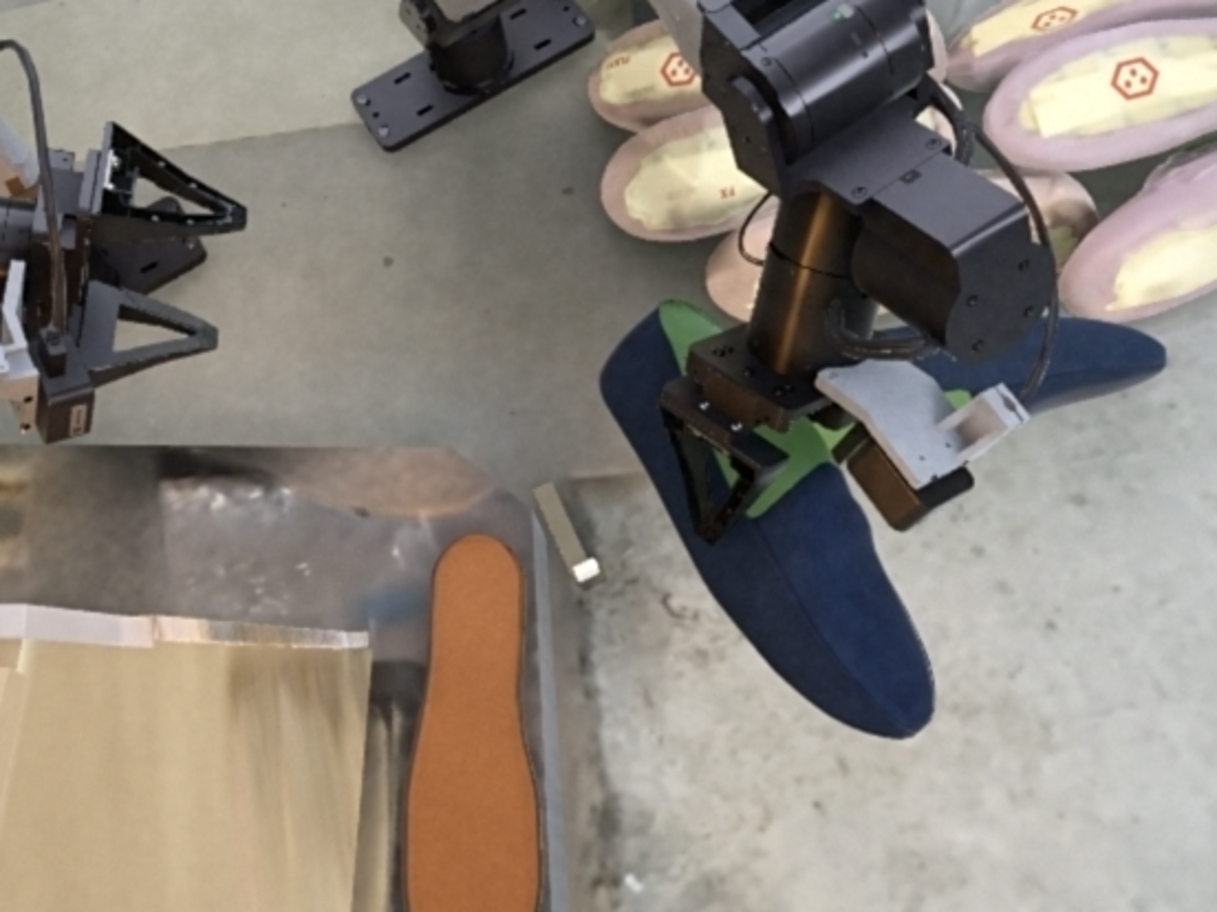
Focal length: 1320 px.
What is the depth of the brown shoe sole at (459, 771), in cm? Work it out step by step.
Actual size ≈ 7.3 cm
Opposite edges: (405, 771), (532, 771)
Size in pixels = 532 - 405 = 127 px
Depth = focal length × actual size / size in pixels = 1320 × 7.3 / 127 = 75.9 cm
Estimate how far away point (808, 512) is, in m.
0.648
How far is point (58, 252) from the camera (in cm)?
58.6
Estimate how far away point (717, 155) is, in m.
0.922
